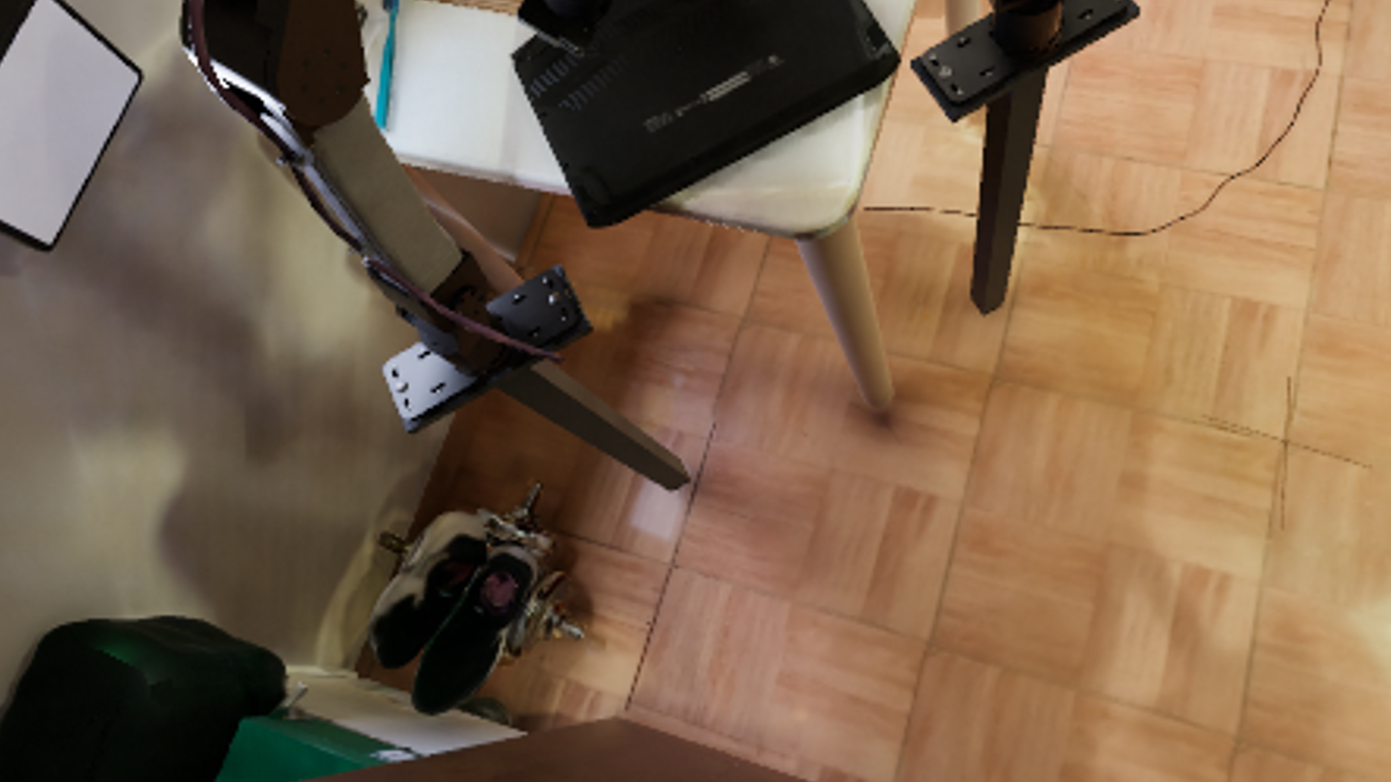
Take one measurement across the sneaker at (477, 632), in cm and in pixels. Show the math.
True span: about 9.7 cm
Edge pixels: (446, 617), (503, 646)
Apparent span = sqrt((503 - 446)^2 + (646 - 617)^2) = 64 px
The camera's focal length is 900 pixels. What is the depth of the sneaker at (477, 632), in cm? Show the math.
Distance from the camera = focal length * true span / apparent span = 900 * 9.7 / 64 = 136.4 cm
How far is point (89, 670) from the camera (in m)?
0.938
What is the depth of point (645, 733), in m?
1.375
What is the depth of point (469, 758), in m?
0.945
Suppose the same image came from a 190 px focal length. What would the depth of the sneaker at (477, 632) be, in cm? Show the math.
Distance from the camera = focal length * true span / apparent span = 190 * 9.7 / 64 = 28.8 cm
